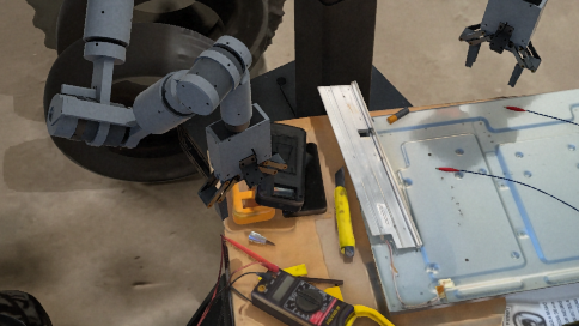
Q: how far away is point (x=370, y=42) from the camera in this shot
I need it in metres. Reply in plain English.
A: Point (x=370, y=42) sits about 2.05 metres away.
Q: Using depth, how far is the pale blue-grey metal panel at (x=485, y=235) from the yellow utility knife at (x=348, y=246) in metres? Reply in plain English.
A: Roughly 0.24 metres in a straight line.
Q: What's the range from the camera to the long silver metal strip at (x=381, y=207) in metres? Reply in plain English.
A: Close to 1.63 metres.
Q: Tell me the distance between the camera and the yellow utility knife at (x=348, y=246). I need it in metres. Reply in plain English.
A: 1.61 metres, roughly.
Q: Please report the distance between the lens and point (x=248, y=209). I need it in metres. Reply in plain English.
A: Its depth is about 1.65 metres.
